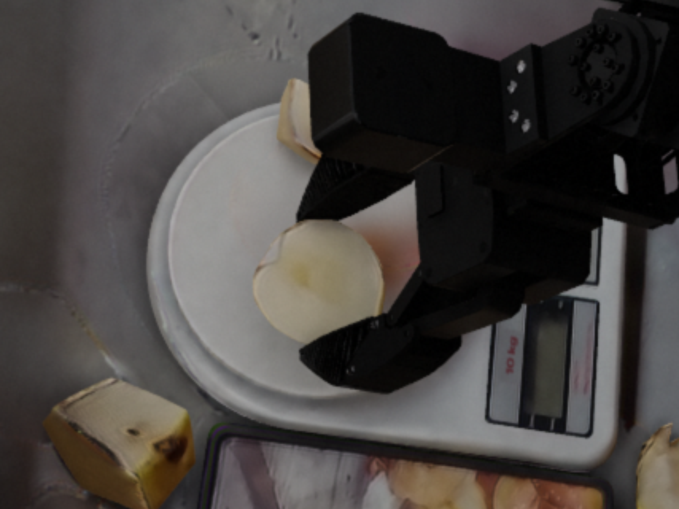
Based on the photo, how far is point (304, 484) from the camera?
96.7 cm

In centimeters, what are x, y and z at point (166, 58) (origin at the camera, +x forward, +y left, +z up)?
(104.5, 9.2, 10.5)

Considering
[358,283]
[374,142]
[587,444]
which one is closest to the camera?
[374,142]

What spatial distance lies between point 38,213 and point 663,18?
1.308ft

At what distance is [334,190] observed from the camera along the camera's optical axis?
0.89m

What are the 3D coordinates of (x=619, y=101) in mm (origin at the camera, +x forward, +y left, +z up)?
(692, -99, 54)

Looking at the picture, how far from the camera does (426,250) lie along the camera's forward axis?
2.643ft

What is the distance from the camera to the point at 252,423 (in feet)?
3.23

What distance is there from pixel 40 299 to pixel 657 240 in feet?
1.07

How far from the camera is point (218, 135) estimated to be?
1.01 m

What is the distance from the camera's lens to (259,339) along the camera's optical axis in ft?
3.14

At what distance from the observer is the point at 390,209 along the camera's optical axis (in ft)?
3.23

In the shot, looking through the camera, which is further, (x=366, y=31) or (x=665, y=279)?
(x=665, y=279)

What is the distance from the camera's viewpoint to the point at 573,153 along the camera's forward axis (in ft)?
2.56

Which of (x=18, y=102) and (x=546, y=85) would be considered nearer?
(x=546, y=85)

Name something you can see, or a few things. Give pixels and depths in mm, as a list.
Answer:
- cut apple [307, 296]: 912 mm

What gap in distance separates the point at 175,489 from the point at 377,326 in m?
0.18

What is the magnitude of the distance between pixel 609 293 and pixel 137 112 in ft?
0.87
